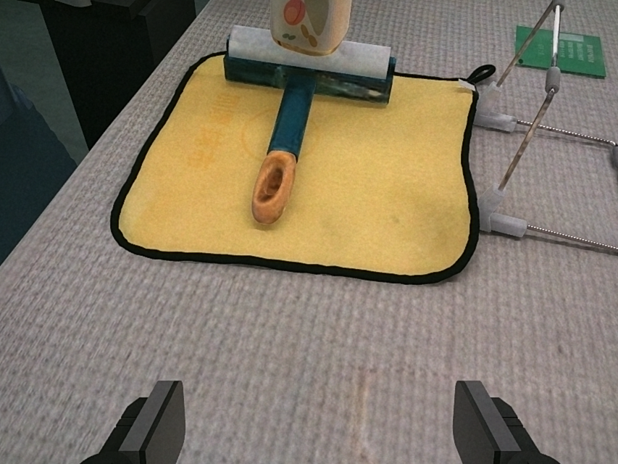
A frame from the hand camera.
Find the depth of the metal folding stand seen at (496, 194). In cm, please. -> Measured from the camera, the metal folding stand seen at (496, 194) is 40.1 centimeters away.
i need the depth for the lint roller seen at (282, 155)
In cm, please. -> The lint roller seen at (282, 155) appears at a camera distance of 44.5 centimeters.
Out of the surface at (274, 51) and the surface at (206, 243), which one is the farther away? -> Of the surface at (274, 51) and the surface at (206, 243), the camera is farther from the surface at (274, 51).
Using depth, how far is the metal folding stand seen at (496, 194) from the surface at (403, 156)? In cm, please. -> The segment joining the metal folding stand seen at (496, 194) and the surface at (403, 156) has a length of 10.6 centimeters.
I'd like the distance from the camera to the surface at (403, 156). In cm, please. -> The depth of the surface at (403, 156) is 48.2 centimeters.
How far does the camera sit from the surface at (436, 240)? In cm, please. -> From where the picture was taken, the surface at (436, 240) is about 40.9 centimeters away.
Let me know the depth of the surface at (365, 280). In cm, please. -> Looking through the camera, the surface at (365, 280) is about 39.5 centimeters away.
